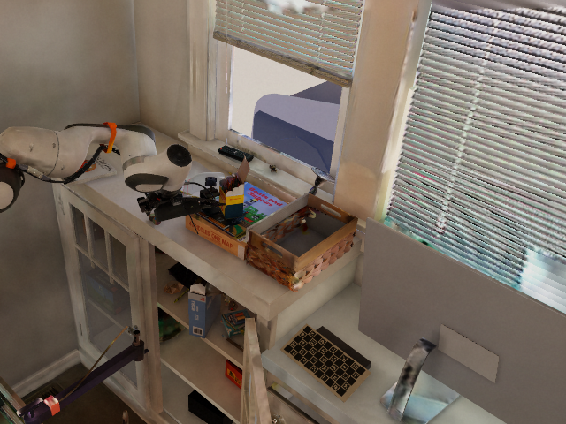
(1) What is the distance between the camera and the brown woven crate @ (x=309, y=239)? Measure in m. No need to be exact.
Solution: 1.9 m from the camera.
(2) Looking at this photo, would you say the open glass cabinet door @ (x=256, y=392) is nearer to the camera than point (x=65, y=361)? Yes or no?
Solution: Yes
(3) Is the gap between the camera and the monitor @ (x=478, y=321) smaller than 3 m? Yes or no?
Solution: Yes
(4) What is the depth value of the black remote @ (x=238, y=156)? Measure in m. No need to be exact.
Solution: Roughly 2.1 m.
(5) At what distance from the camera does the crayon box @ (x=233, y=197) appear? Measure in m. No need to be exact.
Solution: About 1.8 m.
